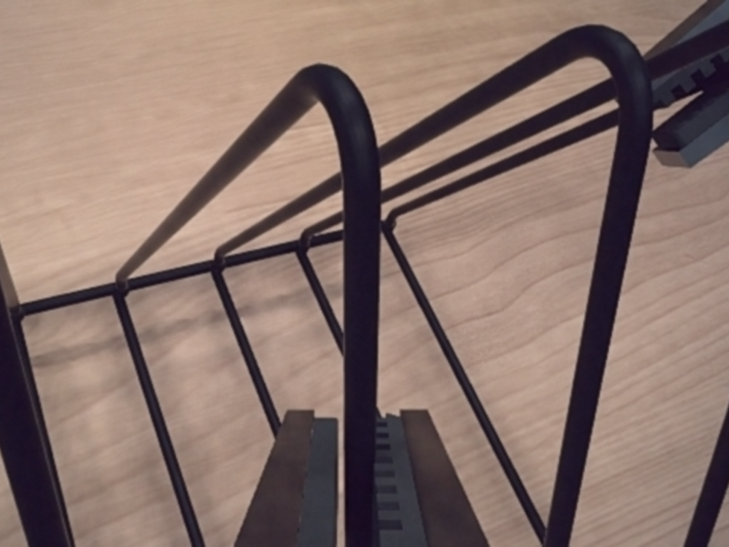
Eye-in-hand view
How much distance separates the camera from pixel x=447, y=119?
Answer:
4.6 inches.
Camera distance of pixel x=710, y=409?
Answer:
12.2 inches.
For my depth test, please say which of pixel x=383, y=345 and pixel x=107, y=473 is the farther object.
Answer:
Pixel x=383, y=345.
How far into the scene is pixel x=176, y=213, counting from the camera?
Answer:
5.6 inches.
